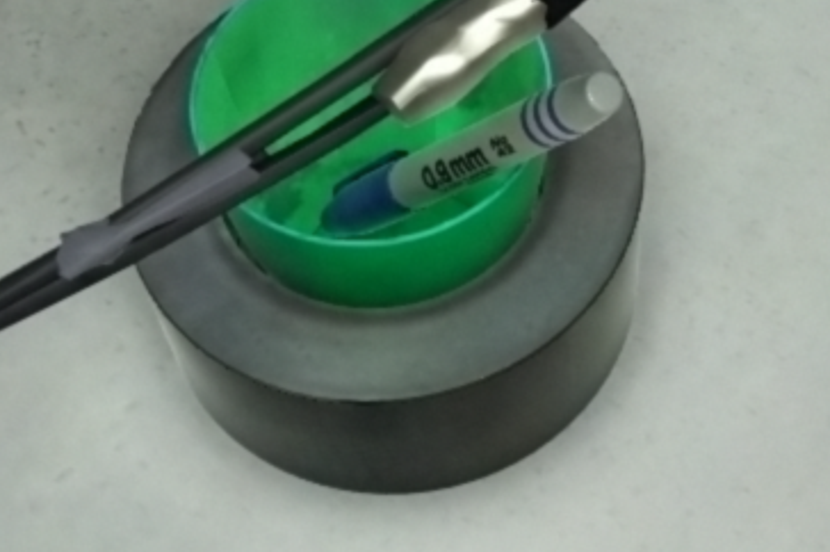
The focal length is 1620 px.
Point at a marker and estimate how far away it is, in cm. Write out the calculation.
Location: (546, 112)
Edge pixels: (494, 114), (518, 164)
Size in pixels = sqrt((518 - 494)^2 + (164 - 114)^2) = 55 px
Real size ≈ 1.1 cm
Depth = focal length * real size / size in pixels = 1620 * 1.1 / 55 = 32.4 cm
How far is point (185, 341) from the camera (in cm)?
34.8
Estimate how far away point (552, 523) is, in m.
0.364
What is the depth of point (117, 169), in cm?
43.3
